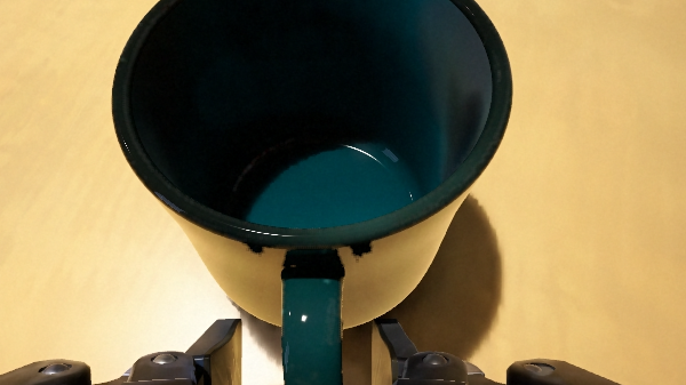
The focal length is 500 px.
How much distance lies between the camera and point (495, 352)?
0.612 feet

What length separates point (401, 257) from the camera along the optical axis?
0.438 feet

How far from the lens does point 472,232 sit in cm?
21.1

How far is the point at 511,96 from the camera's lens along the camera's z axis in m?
0.13

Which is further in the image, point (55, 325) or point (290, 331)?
point (55, 325)

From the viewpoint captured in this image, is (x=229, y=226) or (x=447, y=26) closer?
(x=229, y=226)

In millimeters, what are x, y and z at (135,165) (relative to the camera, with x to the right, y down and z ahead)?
(-49, -6, 116)

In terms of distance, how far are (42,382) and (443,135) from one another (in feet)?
0.44

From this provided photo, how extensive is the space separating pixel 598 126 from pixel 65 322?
0.25 m

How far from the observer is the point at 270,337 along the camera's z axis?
0.19 meters

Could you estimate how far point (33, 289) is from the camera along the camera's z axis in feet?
0.64

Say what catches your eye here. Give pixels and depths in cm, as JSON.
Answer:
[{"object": "dark mug", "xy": [377, 87], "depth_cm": 19.5}]

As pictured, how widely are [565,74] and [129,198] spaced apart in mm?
217

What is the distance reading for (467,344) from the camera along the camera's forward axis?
18.8cm

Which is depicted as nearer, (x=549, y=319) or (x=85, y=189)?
(x=549, y=319)

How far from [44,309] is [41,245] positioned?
0.03m

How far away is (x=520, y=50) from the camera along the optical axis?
0.865ft

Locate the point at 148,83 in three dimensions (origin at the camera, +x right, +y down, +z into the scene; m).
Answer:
(-0.055, -0.031, 0.140)
